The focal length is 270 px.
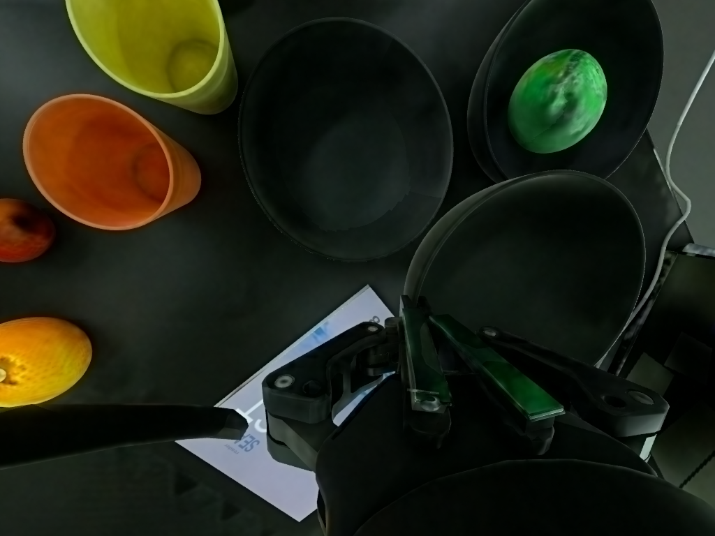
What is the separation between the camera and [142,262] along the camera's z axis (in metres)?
0.258

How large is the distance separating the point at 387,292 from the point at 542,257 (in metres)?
0.154

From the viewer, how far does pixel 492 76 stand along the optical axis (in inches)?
10.15

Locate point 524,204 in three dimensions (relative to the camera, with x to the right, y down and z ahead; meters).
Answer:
(0.127, -0.048, 0.203)

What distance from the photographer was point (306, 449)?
7.7 cm

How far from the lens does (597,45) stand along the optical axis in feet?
0.815

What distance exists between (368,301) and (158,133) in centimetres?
22.5

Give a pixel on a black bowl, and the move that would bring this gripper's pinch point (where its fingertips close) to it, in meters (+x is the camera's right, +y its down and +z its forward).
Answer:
(381, 130), offset (-0.012, -0.158, 0.085)

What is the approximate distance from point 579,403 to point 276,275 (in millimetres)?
256

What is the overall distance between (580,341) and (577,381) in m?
0.162

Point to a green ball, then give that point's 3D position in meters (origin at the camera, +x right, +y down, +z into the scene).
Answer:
[560, 109], at (0.163, -0.127, 0.216)

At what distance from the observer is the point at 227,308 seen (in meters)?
0.285

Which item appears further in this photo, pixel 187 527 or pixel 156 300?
pixel 187 527

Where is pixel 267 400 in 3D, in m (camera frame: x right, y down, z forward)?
(-0.028, 0.041, 0.083)

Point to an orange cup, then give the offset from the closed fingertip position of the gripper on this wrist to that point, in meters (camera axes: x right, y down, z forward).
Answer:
(72, 153), offset (-0.226, -0.103, 0.007)

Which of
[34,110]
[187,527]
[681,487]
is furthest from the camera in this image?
[187,527]

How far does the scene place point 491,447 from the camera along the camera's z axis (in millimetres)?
69

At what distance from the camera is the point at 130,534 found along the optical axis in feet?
1.119

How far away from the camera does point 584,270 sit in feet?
0.705

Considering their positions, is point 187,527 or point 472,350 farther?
point 187,527
